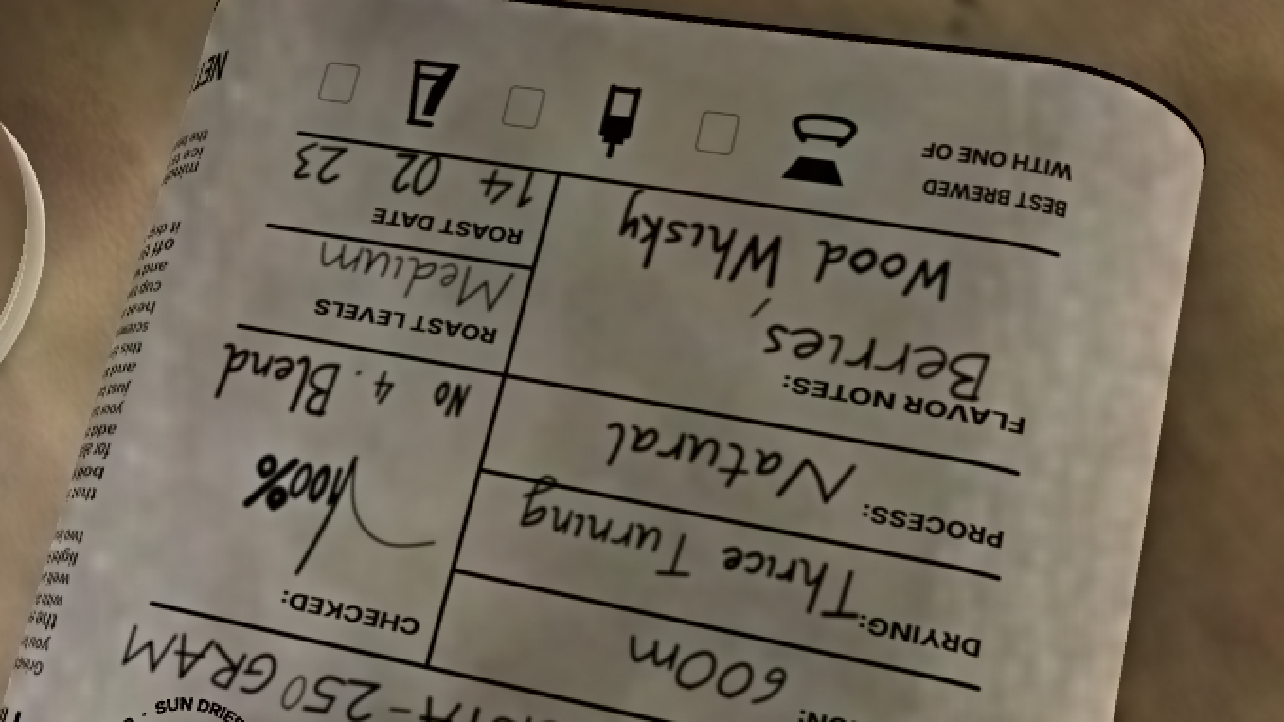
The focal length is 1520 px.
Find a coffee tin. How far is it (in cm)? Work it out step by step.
Position in the image: (430, 578)
Edges: (101, 381), (1120, 669)
Span in pixels = √((1120 - 101)² + (669 - 381)²) = 1059 px
Real span ≈ 10.7 cm
Depth = focal length · real span / span in pixels = 1520 · 10.7 / 1059 = 15.4 cm
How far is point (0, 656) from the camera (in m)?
0.220
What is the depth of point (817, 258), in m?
0.149
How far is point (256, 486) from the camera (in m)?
0.153
